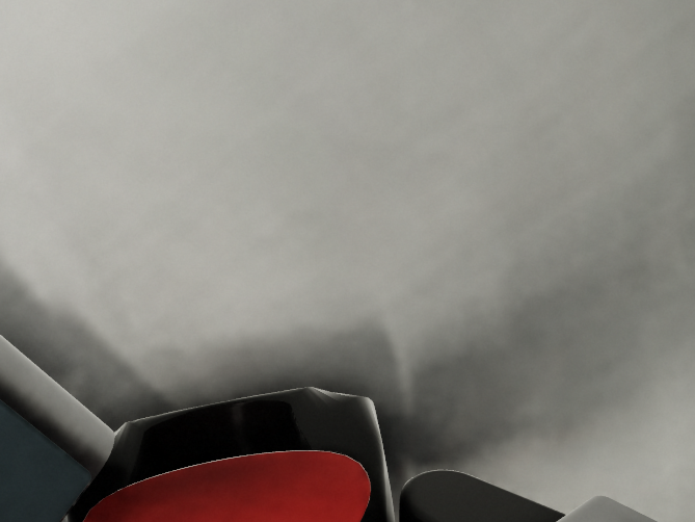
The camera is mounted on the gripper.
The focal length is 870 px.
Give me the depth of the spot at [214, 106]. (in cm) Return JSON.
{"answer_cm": 12.8}
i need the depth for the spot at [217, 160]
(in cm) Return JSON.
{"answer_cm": 13.2}
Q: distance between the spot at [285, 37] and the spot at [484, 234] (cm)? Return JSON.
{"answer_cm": 4.6}
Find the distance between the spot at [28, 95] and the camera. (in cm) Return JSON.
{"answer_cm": 12.3}
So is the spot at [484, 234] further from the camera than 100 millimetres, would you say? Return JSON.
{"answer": true}
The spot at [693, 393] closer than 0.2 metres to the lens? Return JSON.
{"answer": true}
